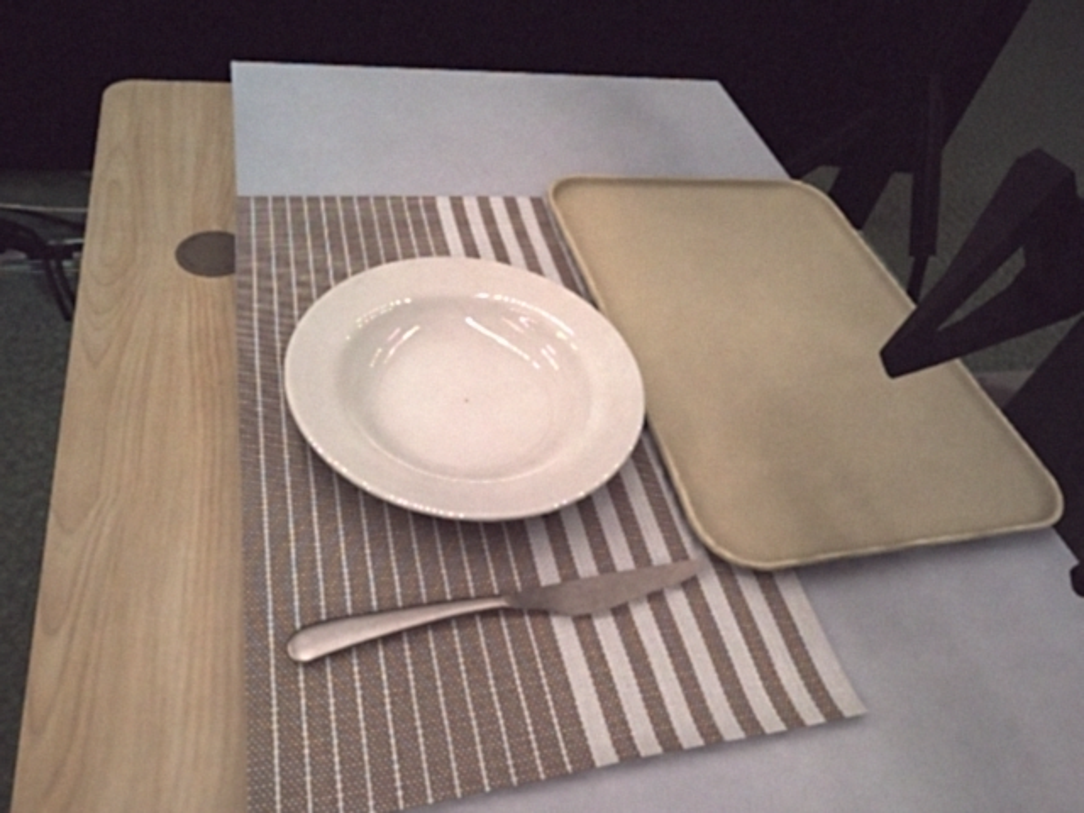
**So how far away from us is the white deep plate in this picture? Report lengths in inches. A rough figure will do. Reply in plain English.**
The white deep plate sits 21 inches from the camera.

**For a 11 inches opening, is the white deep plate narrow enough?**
Yes.

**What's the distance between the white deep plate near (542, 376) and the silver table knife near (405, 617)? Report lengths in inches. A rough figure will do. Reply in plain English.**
distance from the white deep plate near (542, 376) to the silver table knife near (405, 617) is roughly 7 inches

